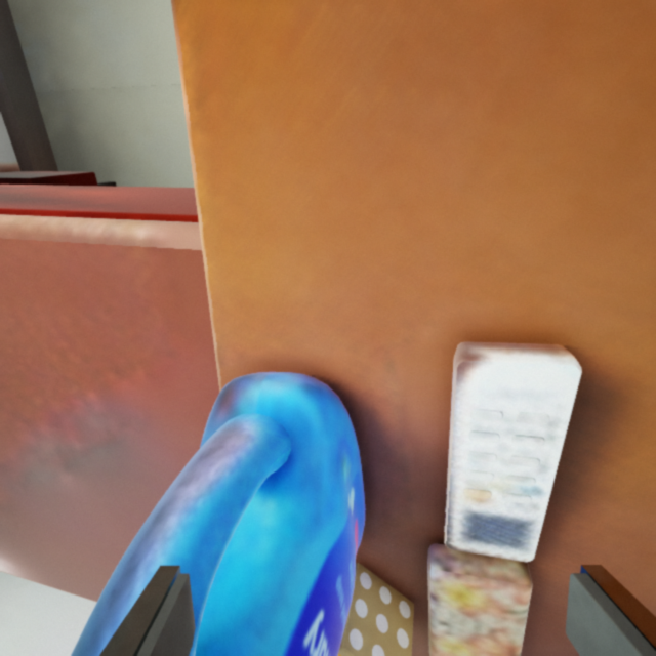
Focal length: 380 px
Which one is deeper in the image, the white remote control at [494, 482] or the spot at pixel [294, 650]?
the white remote control at [494, 482]
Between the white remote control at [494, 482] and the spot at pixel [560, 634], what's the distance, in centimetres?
15.7 centimetres
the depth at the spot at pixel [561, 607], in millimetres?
237 millimetres
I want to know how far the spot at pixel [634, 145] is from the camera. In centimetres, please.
13.1 centimetres
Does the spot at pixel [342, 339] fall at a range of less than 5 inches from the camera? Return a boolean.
false
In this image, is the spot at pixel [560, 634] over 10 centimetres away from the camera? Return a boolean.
true
